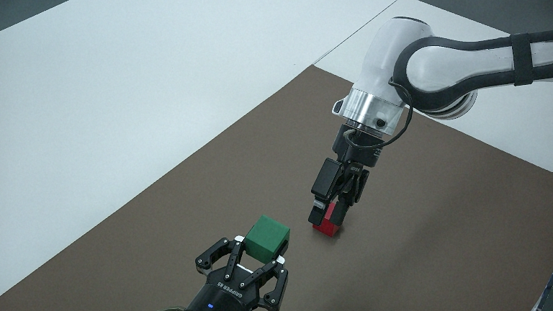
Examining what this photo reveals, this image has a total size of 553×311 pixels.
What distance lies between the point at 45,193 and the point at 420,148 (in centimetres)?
89.1

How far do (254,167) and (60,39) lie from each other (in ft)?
2.543

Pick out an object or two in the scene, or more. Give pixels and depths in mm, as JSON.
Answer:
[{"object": "green block", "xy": [260, 243], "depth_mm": 878}]

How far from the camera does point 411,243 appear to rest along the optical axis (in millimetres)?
1290

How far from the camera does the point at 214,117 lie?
156.2cm

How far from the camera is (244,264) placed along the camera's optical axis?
48.10 inches

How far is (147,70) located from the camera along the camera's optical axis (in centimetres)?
169.8

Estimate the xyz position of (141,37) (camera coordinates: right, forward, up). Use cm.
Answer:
(-40.4, 181.9, 35.2)

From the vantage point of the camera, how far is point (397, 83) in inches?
33.06

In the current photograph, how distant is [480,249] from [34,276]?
2.969ft

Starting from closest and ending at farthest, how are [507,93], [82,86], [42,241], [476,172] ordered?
[42,241]
[476,172]
[82,86]
[507,93]

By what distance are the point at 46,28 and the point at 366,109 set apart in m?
1.261

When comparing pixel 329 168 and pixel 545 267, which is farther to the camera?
pixel 545 267

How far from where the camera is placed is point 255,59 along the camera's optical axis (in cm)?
177.2

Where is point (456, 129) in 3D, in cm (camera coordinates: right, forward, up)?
(46.7, 158.1, 6.6)

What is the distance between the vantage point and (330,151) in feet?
4.897

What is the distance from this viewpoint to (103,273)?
3.883ft

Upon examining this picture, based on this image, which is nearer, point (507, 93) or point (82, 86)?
point (82, 86)
